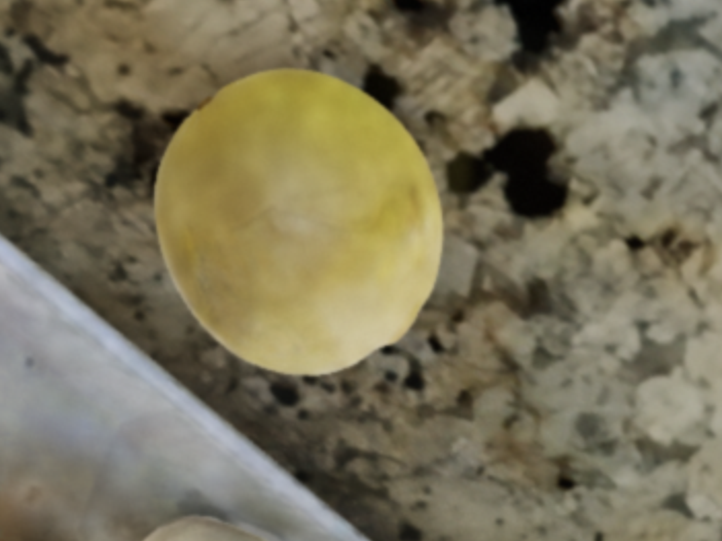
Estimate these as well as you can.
Q: What is the depth value of pixel 237,179? Roughly is fine. Spell it out.
A: Seventeen centimetres
Q: What's nearer the camera in this picture, pixel 638,169 or the round yellow fruit at 251,192?
A: The round yellow fruit at 251,192
Q: What's the range from the camera to pixel 482,21? Roughly is fine. Spell it out.
A: Twenty centimetres
Q: From where this photo was taken, how far away is pixel 221,276? Roughly is fine. Spell it out.
A: Seventeen centimetres
Q: Measure pixel 196,64 to pixel 237,179, straight line. Roughly is fine. Spell it out.
A: Six centimetres
Q: Of pixel 597,40 and pixel 75,149, which is a longer way from the camera?
A: Pixel 75,149
Q: I want to know how far pixel 196,64 is from the camera. Roughly is fine. Spell it out.
A: Twenty-one centimetres
